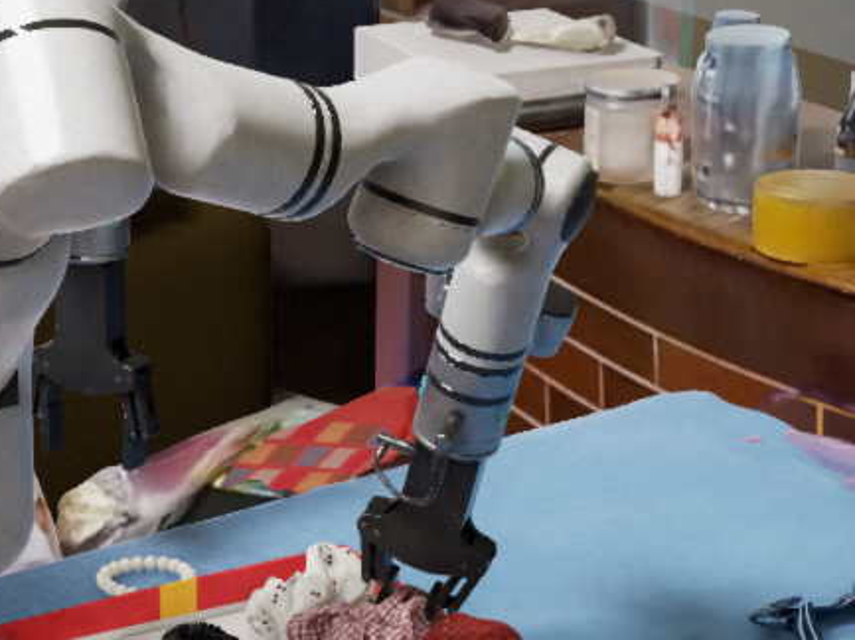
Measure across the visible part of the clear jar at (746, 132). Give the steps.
Physical span: about 16.5 cm
Endpoints: (746, 23), (746, 212)
Span in pixels = 212 - 23 = 189 px
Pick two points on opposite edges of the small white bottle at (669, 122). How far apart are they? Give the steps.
Physical span: about 10.1 cm
Endpoints: (669, 81), (669, 195)
Span in pixels = 195 - 81 = 114 px
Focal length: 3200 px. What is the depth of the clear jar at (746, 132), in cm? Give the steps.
Distance = focal length * physical span / span in pixels = 3200 * 16.5 / 189 = 279.4 cm
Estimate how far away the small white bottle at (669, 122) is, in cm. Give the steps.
Distance = focal length * physical span / span in pixels = 3200 * 10.1 / 114 = 283.5 cm
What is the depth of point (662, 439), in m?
2.48
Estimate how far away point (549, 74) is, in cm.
303.1
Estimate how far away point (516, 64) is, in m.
3.04
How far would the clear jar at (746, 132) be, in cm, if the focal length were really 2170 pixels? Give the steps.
Distance = focal length * physical span / span in pixels = 2170 * 16.5 / 189 = 189.4 cm
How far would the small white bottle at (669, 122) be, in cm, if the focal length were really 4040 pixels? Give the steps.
Distance = focal length * physical span / span in pixels = 4040 * 10.1 / 114 = 357.9 cm
